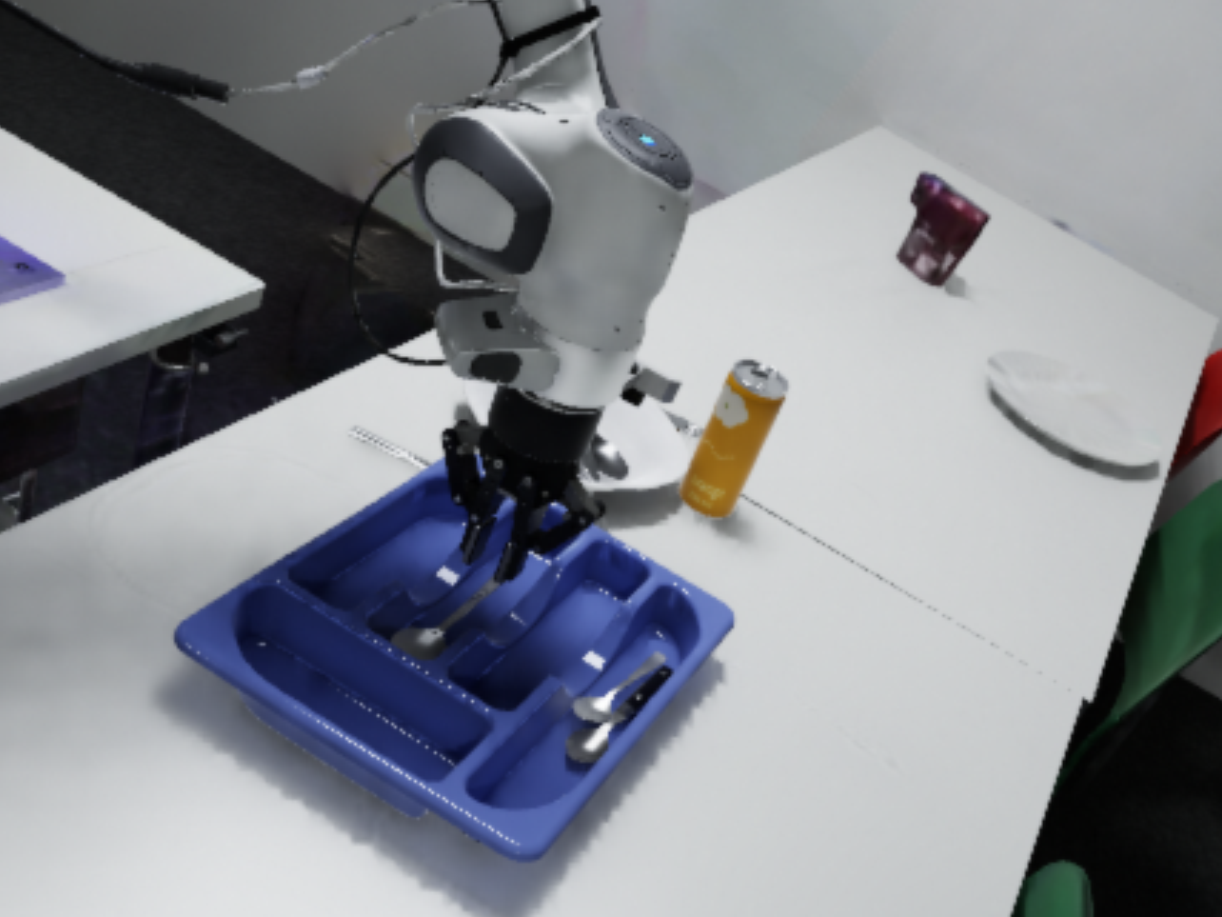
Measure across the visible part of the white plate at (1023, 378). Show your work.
True span ≈ 26.3 cm
Edges: (985, 364), (1161, 452)
Span in pixels = √((1161 - 985)² + (452 - 364)²) = 197 px
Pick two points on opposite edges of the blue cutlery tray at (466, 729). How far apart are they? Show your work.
True span ≈ 28.2 cm
Edges: (307, 542), (630, 751)
Span in pixels = √((630 - 307)² + (751 - 542)²) = 385 px
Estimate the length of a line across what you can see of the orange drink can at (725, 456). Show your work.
True span ≈ 15.3 cm
Edges: (701, 513), (765, 365)
Span in pixels = √((765 - 701)² + (513 - 365)²) = 161 px
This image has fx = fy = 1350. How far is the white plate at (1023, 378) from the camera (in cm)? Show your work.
Distance = focal length · true span / span in pixels = 1350 · 26.3 / 197 = 180.2 cm
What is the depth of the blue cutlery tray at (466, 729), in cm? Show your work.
Distance = focal length · true span / span in pixels = 1350 · 28.2 / 385 = 98.9 cm
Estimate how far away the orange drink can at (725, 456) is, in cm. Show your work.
Distance = focal length · true span / span in pixels = 1350 · 15.3 / 161 = 128.3 cm
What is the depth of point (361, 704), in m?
0.93
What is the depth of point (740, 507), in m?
1.33
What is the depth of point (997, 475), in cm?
161.5
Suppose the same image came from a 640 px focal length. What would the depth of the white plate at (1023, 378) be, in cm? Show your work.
Distance = focal length · true span / span in pixels = 640 · 26.3 / 197 = 85.4 cm
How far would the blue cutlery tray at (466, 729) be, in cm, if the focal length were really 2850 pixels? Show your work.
Distance = focal length · true span / span in pixels = 2850 · 28.2 / 385 = 208.8 cm
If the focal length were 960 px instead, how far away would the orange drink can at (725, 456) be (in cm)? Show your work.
Distance = focal length · true span / span in pixels = 960 · 15.3 / 161 = 91.2 cm
